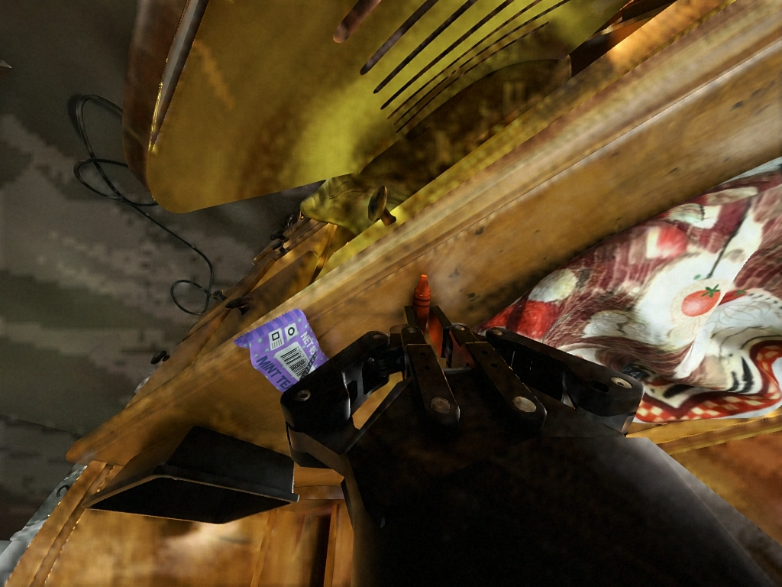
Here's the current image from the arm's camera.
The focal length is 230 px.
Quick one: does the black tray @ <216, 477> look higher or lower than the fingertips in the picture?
lower

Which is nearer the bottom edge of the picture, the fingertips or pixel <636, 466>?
pixel <636, 466>

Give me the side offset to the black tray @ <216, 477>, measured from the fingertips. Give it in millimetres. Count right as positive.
-203

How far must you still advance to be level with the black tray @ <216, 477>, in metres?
0.022

